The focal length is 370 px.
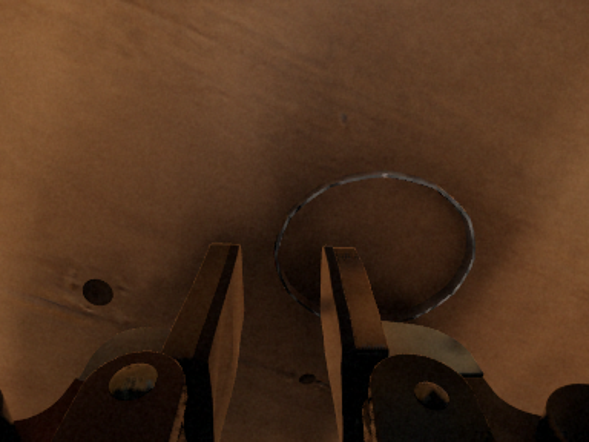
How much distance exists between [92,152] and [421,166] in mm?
81

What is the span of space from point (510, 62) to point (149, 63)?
0.081 metres

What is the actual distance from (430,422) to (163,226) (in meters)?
0.079

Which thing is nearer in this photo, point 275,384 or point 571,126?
point 571,126

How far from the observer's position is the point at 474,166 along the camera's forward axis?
9.4 cm

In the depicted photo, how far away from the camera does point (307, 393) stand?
0.403 ft

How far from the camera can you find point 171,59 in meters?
0.083

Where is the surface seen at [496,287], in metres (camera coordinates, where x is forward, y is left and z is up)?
(0.108, -0.058, -0.019)

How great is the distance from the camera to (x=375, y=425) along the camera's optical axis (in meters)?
0.040

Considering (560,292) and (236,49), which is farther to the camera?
(560,292)

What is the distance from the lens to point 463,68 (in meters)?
0.085

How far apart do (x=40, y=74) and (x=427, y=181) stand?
0.093m

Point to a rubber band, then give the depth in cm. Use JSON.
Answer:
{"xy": [361, 175], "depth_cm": 9.0}

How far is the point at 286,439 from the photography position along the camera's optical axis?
131 mm

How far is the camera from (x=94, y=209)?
0.096 m

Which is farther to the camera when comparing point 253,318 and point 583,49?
point 253,318

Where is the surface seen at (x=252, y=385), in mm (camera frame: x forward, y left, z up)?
(121, 14, -54)

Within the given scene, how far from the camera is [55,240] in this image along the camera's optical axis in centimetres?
10.0
